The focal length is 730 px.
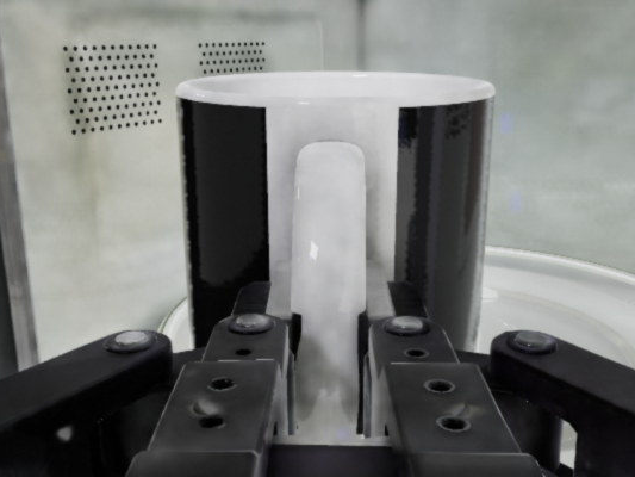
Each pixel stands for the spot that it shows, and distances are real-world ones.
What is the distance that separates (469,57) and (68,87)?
0.832 feet

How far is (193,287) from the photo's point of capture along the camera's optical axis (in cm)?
18.4

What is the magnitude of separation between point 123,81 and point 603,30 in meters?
0.27

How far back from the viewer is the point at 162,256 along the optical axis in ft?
1.26

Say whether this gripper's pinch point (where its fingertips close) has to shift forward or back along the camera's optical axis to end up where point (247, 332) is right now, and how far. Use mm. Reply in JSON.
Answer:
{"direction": "back", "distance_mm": 50}

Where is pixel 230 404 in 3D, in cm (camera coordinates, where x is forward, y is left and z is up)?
(8.0, 1.0, -1.8)

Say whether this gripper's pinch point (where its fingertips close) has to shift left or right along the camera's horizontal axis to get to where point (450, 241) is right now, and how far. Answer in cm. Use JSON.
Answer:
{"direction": "right", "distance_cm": 2.9}

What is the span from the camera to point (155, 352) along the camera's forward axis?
107mm

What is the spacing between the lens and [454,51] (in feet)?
1.53

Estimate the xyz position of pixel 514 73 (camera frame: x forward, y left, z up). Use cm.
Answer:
(44.8, -12.1, 10.1)

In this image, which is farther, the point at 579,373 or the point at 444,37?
the point at 444,37

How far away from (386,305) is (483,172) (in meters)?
0.06

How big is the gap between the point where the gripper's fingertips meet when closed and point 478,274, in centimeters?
4.4

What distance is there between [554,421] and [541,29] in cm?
37.2

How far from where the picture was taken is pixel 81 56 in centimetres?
32.3

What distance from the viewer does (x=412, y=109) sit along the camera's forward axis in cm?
15.2

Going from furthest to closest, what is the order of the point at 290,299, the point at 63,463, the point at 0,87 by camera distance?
the point at 0,87 → the point at 290,299 → the point at 63,463

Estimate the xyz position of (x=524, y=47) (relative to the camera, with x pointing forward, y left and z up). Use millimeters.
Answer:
(441, -125, 116)

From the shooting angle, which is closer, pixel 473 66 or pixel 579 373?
pixel 579 373

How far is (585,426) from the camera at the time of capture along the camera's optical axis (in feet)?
0.31

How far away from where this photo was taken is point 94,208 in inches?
13.54

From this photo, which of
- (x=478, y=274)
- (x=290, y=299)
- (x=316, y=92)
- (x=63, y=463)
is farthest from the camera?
(x=316, y=92)

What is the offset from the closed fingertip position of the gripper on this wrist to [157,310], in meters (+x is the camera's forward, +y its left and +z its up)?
(0.226, 0.087, -0.024)

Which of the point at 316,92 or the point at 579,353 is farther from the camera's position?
the point at 316,92

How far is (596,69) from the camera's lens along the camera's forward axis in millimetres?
419

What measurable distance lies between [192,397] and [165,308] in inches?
12.51

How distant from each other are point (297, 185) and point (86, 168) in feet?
0.76
